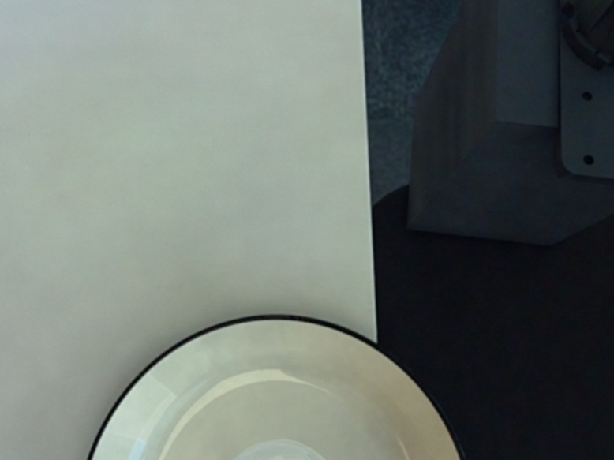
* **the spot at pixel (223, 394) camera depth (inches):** 10.9
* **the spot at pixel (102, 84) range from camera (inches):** 13.2
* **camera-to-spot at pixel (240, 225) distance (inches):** 12.3
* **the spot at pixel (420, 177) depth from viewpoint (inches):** 19.8
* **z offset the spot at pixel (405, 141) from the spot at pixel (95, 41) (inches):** 32.3
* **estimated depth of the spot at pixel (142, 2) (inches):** 13.9
